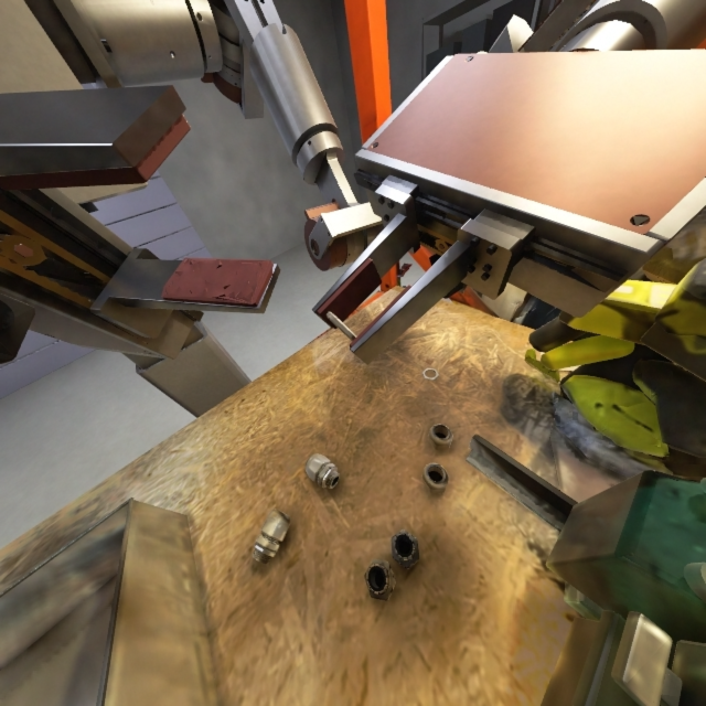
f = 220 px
Prompt: Relative to the camera, is the gland seen at (x=274, y=524) nearer than the surface at (x=596, y=113)? Return a boolean.
Response: false

Prompt: Relative to the camera, is the surface at (x=231, y=633) nearer than the surface at (x=521, y=158)? Return a boolean.
Response: false

Prompt: Relative to the camera, is the surface at (x=223, y=469) nearer than the surface at (x=341, y=513)? Return a boolean.
Response: false

Prompt: Relative to the camera, is the surface at (x=472, y=489) nearer than the surface at (x=585, y=537)? Return a boolean.
Response: false

Prompt: Checking: how far is the gland seen at (x=274, y=524) from the surface at (x=585, y=537)? In centimeters, please. No need to be exact. Digits only.
Response: 28

Prompt: Now find how far the surface at (x=521, y=158) is from the surface at (x=223, y=469). In centimeters, please. No need to be exact. Digits only.
Response: 46

Prompt: Give me the direct distance from the surface at (x=341, y=513) to the surface at (x=231, y=633). In centimeters, please. No need to be exact. Digits only.
Response: 14

Prompt: distance from the surface at (x=472, y=489) to the surface at (x=596, y=113)? In centimeters, please. No need to be exact. Digits only.
Response: 32

